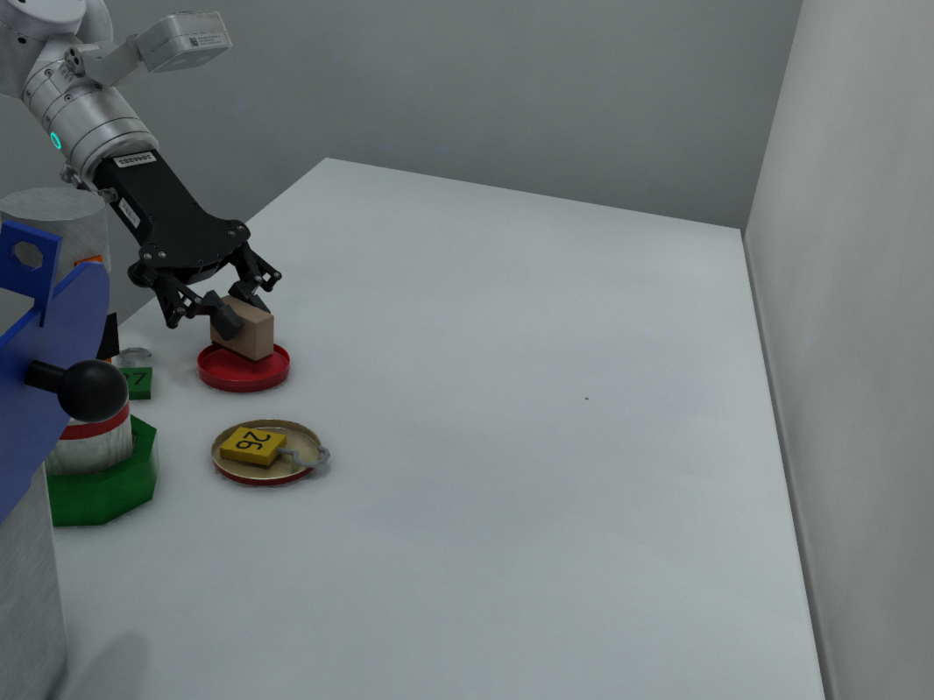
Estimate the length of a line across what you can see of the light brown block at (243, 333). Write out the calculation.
Physical span ≈ 3.7 cm
Opposite edges: (234, 353), (256, 307)
Span in the image = sqrt((256 - 234)^2 + (353 - 307)^2) = 51 px
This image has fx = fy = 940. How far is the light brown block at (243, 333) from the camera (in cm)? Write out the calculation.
Distance = focal length * physical span / span in the image = 940 * 3.7 / 51 = 68.2 cm
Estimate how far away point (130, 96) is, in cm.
113.2
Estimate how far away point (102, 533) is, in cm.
51.4
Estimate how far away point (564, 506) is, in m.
0.59
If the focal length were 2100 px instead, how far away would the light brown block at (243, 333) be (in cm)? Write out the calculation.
Distance = focal length * physical span / span in the image = 2100 * 3.7 / 51 = 152.4 cm
